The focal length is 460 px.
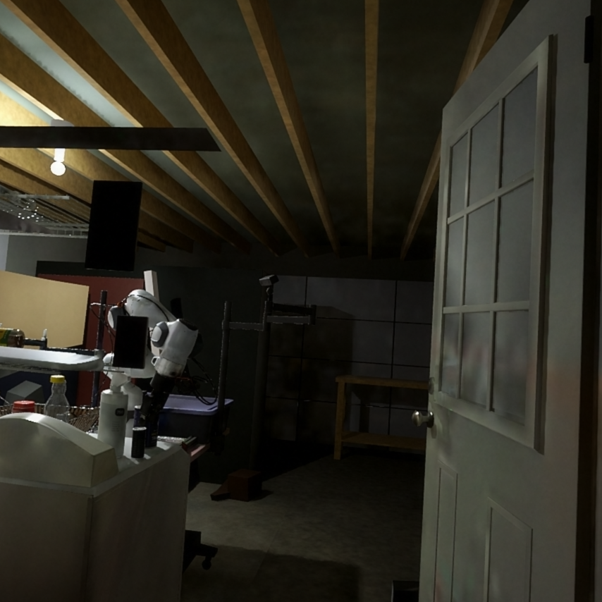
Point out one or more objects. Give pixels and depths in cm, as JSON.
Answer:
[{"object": "white bottle", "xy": [117, 409], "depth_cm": 143.2}]

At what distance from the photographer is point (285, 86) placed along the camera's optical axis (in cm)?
211.5

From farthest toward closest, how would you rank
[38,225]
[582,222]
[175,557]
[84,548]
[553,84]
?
[175,557]
[38,225]
[84,548]
[553,84]
[582,222]

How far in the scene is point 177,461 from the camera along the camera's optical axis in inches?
66.29

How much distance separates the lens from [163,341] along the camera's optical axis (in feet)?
4.827

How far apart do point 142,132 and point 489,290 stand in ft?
3.134

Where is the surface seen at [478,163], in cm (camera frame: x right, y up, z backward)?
(53.2, 41.1, -140.2)

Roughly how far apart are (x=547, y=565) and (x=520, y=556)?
100mm

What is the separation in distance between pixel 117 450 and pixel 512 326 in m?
1.202

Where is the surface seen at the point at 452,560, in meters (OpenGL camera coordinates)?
(0.445, -0.764, -1.364)

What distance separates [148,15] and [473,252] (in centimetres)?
140.5

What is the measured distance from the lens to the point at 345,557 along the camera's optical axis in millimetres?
2824

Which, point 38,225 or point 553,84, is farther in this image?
point 38,225

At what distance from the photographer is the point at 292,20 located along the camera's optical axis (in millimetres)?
1821

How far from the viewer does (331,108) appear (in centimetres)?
249.4

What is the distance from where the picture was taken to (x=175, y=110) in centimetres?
260.7

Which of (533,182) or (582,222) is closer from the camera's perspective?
(582,222)

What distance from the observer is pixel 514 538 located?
1065 millimetres
